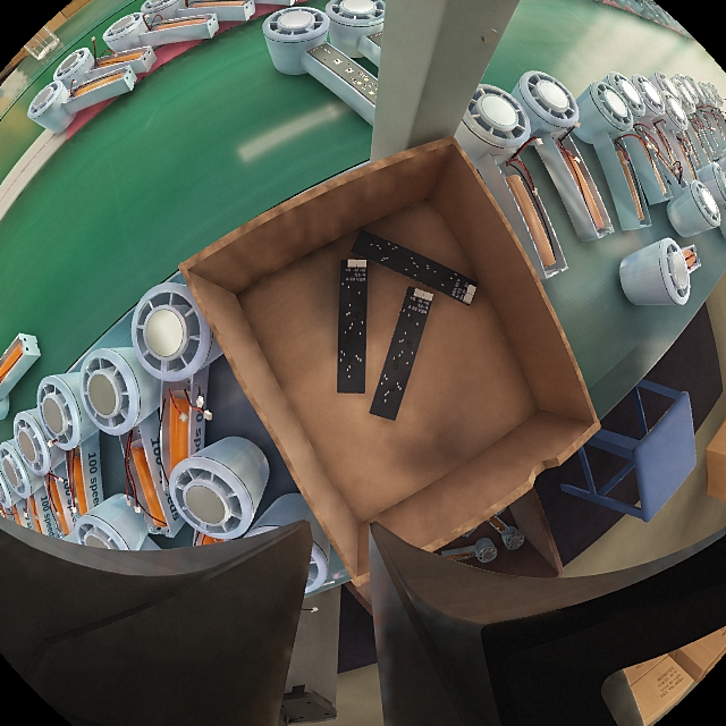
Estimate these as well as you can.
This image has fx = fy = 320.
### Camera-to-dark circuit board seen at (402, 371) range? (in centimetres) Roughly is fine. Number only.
22

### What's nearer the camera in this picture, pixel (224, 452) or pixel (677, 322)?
pixel (224, 452)

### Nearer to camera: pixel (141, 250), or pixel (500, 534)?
pixel (141, 250)

